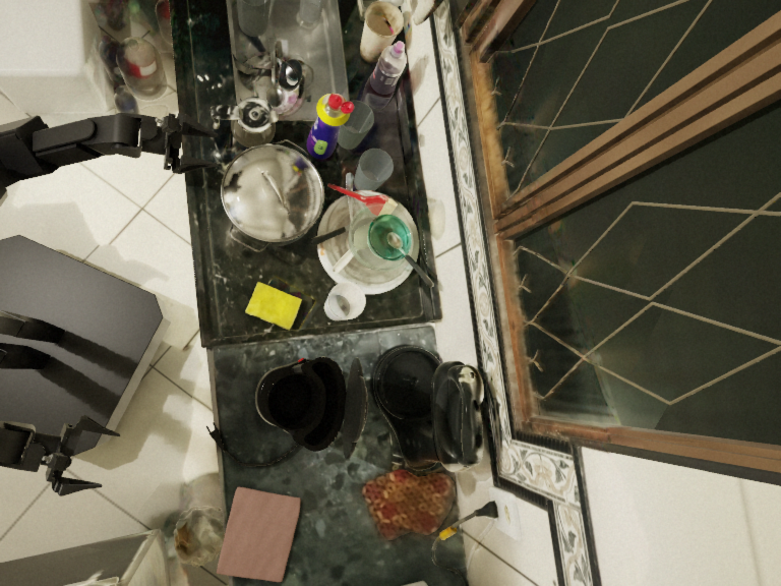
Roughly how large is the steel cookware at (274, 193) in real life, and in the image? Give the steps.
Actual size ≈ 23.2 cm
Edges: (220, 193), (323, 193)
Size in the image = 323 - 220 = 103 px
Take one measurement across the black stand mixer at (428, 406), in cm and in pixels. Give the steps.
Actual size ≈ 28.6 cm
Edges: (427, 468), (429, 352)
Size in the image = √((429 - 427)² + (468 - 352)²) = 116 px
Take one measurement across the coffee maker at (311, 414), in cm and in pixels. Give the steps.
Actual size ≈ 17.9 cm
Edges: (311, 359), (311, 450)
Size in the image = 450 - 359 = 91 px
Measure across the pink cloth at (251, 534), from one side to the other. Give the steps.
Actual size ≈ 15.5 cm
Edges: (225, 528), (291, 543)
Size in the image = √((291 - 225)² + (543 - 528)²) = 68 px
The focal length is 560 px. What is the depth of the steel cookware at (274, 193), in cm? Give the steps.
Depth = focal length × actual size / size in the image = 560 × 23.2 / 103 = 126.1 cm
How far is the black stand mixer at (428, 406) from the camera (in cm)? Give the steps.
Depth = focal length × actual size / size in the image = 560 × 28.6 / 116 = 138.1 cm
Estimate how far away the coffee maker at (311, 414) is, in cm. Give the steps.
Depth = focal length × actual size / size in the image = 560 × 17.9 / 91 = 110.2 cm
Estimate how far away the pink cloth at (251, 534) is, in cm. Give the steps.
Depth = focal length × actual size / size in the image = 560 × 15.5 / 68 = 127.6 cm
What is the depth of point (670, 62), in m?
0.679
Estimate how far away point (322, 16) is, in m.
1.662
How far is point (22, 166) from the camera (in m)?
1.149
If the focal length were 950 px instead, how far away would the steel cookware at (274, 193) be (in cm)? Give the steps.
Depth = focal length × actual size / size in the image = 950 × 23.2 / 103 = 214.0 cm
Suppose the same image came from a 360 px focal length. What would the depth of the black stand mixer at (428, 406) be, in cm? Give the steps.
Depth = focal length × actual size / size in the image = 360 × 28.6 / 116 = 88.8 cm
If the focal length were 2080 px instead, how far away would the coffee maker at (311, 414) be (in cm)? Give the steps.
Depth = focal length × actual size / size in the image = 2080 × 17.9 / 91 = 409.1 cm
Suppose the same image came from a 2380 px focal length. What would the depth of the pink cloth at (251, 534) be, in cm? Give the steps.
Depth = focal length × actual size / size in the image = 2380 × 15.5 / 68 = 542.5 cm
